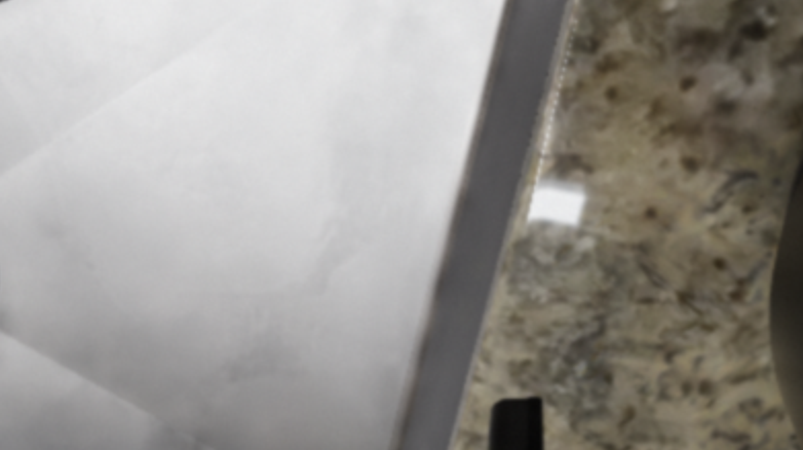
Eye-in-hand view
Operator: Determine if the end effector, advanced 70cm along its pointing direction, would still be short of the spot at column 498, row 103.
Robot: No.
Operator: From the wrist camera view, is the spot at column 498, row 103 on the gripper's left side?
Robot: Yes.
